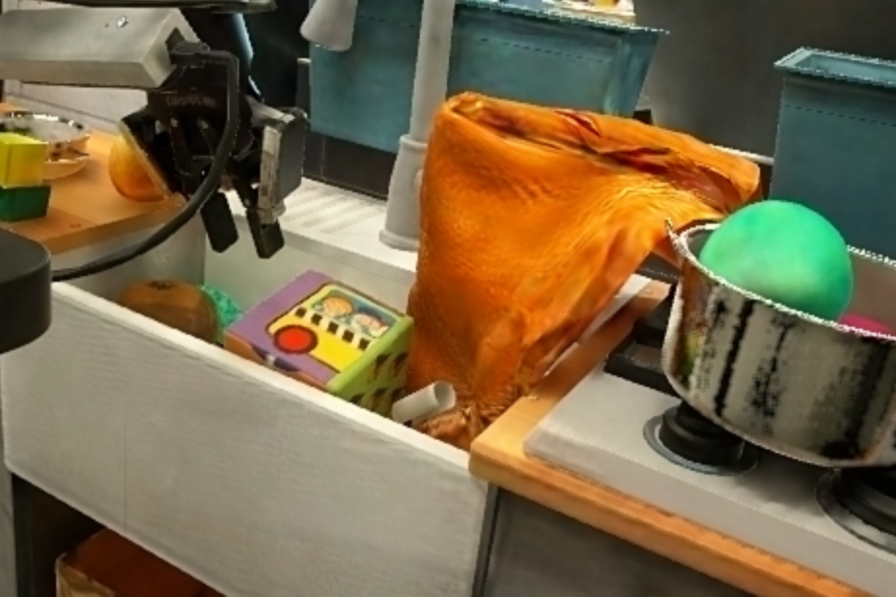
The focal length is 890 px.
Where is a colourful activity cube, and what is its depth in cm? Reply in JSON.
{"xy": [360, 335], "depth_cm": 49.0}
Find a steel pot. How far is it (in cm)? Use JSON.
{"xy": [873, 426], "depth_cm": 33.5}
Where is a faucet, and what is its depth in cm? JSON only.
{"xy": [337, 2], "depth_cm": 62.8}
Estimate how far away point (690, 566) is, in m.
0.360
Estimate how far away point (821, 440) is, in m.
0.339
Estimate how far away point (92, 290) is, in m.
0.617
